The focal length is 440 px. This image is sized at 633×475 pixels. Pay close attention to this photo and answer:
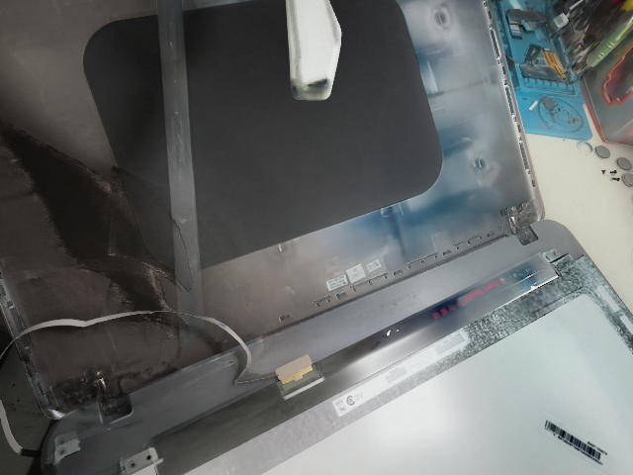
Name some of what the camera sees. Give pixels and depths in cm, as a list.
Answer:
- display cable connector [298, 364]: 26.5 cm
- flat cable [47, 324]: 23.9 cm
- white utility knife [316, 74]: 15.7 cm

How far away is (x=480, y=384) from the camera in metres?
0.28

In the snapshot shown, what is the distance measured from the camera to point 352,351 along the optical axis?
10.77 inches

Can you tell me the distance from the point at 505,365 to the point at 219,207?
21.1 centimetres

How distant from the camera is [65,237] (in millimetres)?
252

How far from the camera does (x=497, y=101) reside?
35.2 cm

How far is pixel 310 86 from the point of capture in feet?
0.51

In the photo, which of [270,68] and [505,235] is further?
[505,235]

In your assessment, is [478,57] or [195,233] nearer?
[195,233]

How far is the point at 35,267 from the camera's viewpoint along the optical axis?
9.71 inches

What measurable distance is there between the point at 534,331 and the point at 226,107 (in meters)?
0.25

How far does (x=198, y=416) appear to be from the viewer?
0.25 m

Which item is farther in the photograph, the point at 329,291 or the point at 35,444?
the point at 35,444

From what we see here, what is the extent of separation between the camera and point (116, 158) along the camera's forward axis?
10.25 inches

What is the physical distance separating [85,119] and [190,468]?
0.669ft

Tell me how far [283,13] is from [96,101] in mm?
133

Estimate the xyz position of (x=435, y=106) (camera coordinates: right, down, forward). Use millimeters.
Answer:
(90, -99, 333)

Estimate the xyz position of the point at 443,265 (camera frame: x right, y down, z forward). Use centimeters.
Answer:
(9.1, 2.0, 31.5)
